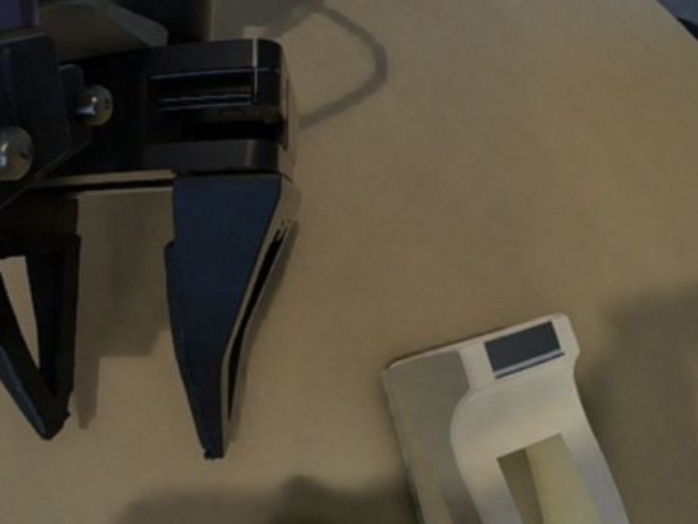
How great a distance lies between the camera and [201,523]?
0.136 meters

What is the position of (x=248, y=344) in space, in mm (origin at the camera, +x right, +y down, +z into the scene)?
(-36, 30, 161)

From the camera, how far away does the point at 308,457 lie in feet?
0.485

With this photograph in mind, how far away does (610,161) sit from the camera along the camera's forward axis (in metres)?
0.203

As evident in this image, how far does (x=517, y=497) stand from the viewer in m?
0.136

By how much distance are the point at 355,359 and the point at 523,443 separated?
67 millimetres

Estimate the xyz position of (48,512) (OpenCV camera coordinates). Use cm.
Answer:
(-11.4, 9.7, 13.0)

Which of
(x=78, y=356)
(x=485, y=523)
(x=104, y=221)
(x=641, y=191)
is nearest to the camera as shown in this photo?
(x=485, y=523)

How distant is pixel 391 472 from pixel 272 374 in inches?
2.14

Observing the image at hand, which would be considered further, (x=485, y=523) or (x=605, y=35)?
(x=605, y=35)

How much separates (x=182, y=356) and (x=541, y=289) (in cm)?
14.1

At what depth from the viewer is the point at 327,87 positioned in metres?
0.208

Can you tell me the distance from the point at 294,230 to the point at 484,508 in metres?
0.121

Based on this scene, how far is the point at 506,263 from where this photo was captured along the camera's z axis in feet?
0.587

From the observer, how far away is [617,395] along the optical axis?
160 mm

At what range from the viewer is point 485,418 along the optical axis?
119 millimetres

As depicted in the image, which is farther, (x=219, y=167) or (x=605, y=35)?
(x=605, y=35)
